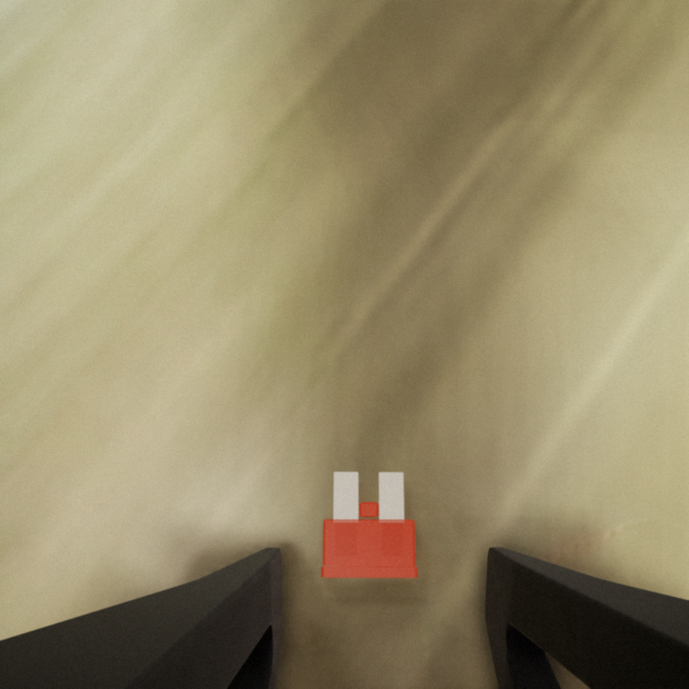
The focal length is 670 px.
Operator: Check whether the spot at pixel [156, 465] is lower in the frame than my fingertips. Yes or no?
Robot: No.
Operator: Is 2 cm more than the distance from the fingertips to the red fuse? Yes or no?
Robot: Yes.
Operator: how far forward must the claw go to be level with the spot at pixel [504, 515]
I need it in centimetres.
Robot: 1.3 cm.
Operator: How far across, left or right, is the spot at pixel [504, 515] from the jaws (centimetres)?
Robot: 2.4 cm right.
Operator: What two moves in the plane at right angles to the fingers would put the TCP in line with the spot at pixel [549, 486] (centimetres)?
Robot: 3.3 cm right, then 1.1 cm up.
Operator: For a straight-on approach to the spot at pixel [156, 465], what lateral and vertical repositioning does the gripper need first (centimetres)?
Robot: 4.4 cm left, then 1.5 cm up.
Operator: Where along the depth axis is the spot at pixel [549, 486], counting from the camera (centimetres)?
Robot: 13.2 cm.
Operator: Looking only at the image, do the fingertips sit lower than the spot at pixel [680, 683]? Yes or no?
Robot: No.
